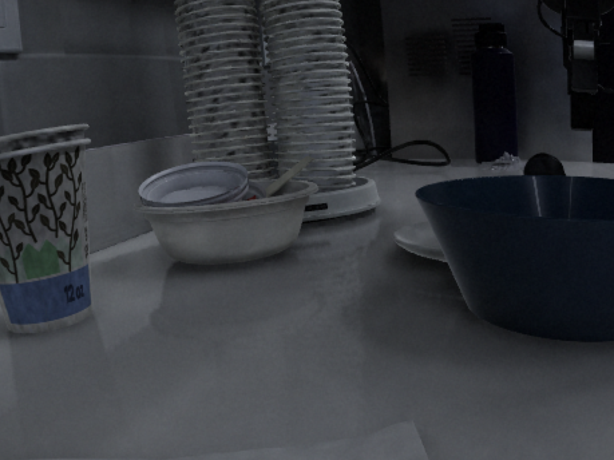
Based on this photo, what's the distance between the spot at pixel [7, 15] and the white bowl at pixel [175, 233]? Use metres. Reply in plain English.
I'd say 0.263 meters.

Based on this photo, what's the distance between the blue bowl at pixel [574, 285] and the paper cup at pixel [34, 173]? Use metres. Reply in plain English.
I'd say 0.289 meters.

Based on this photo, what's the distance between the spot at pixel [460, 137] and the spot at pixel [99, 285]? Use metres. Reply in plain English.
I'd say 1.072 meters.

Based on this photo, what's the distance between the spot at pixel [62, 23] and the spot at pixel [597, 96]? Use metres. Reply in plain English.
I'd say 1.103 meters.

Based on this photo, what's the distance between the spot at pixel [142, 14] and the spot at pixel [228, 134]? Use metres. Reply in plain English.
I'd say 0.203 meters.

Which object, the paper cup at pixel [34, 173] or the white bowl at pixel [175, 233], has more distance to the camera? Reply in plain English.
The white bowl is the more distant one.

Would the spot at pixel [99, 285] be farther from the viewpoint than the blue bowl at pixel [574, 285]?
Yes

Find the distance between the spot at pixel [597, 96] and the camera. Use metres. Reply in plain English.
The depth is 1.227 meters.

